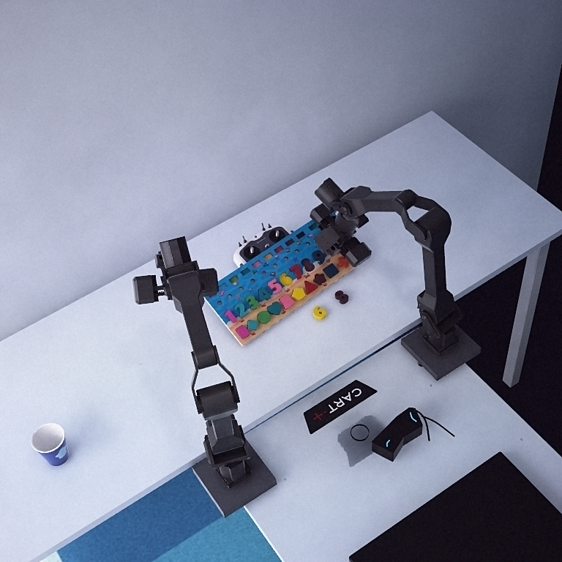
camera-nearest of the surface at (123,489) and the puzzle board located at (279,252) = The surface at (123,489).
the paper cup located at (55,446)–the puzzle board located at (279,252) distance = 0.75 metres.
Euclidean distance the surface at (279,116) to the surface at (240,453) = 0.98 metres.
